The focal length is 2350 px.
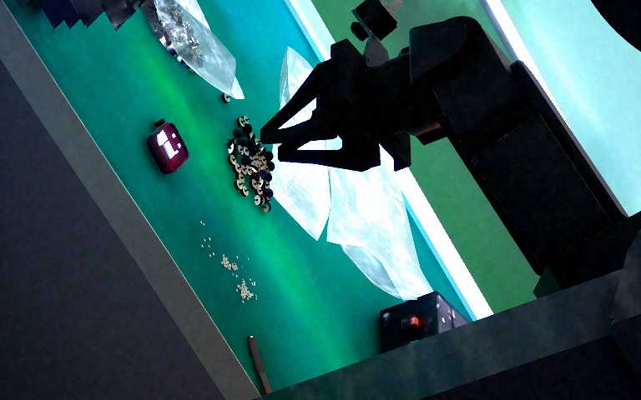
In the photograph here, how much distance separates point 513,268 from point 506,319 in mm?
1045

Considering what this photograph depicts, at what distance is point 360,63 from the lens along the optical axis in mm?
1854

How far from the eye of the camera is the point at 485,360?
1.255 m

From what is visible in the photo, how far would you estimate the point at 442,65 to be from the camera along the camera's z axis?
179.3 cm

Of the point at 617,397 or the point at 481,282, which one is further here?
the point at 481,282

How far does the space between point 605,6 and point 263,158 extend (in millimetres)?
691

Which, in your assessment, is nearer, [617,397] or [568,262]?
[617,397]

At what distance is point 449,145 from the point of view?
7.520 ft

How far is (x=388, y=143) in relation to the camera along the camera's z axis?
6.072 feet

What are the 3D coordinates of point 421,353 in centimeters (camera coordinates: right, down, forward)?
(5.6, 8.5, 130.4)

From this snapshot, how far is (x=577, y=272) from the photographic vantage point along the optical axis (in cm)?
169.8

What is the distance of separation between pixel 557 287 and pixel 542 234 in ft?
0.142

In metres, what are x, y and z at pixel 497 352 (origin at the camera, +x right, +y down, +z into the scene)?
(0.095, 0.081, 1.256)

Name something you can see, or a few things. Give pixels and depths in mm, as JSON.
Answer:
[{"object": "large clear plastic bag", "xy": [389, 266], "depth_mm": 1968}, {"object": "small rounded block", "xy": [160, 142], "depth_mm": 1773}, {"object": "tweezers", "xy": [250, 342], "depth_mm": 1806}]

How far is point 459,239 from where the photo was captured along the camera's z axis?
7.332 ft

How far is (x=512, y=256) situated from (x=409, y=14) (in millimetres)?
261

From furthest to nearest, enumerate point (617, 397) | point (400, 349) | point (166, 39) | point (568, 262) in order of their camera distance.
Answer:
point (166, 39) → point (568, 262) → point (400, 349) → point (617, 397)

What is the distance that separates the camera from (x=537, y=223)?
1.732 meters
